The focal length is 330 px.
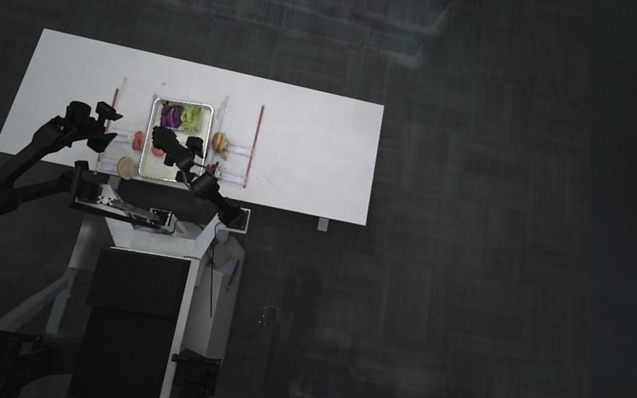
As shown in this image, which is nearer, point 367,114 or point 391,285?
point 367,114

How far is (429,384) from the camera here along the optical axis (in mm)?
2095

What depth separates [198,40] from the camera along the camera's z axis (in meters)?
2.364

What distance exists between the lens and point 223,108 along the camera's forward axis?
1503 millimetres

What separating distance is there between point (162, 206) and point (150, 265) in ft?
3.232

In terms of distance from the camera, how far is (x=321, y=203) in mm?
1471

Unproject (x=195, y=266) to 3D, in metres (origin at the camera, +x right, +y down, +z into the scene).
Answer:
(-0.514, 0.284, 1.371)

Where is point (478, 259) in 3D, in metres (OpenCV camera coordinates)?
(1.111, 0.424, 2.286)

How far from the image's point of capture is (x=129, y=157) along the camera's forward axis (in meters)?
1.359

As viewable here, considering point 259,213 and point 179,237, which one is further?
point 259,213

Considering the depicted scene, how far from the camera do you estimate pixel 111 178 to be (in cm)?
208.8

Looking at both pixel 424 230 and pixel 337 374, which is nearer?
pixel 337 374

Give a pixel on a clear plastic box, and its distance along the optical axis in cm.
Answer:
(186, 104), 145.8 cm

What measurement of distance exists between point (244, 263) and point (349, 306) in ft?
2.400

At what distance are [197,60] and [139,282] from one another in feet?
5.657

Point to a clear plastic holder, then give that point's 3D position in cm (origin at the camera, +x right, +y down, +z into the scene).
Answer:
[222, 175], at (-41.9, -10.1, 144.3)

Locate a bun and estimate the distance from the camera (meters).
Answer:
(124, 170), 1.346 meters

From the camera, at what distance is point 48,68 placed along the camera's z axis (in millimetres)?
1450

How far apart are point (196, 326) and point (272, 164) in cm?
85.5

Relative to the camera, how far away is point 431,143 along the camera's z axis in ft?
7.917
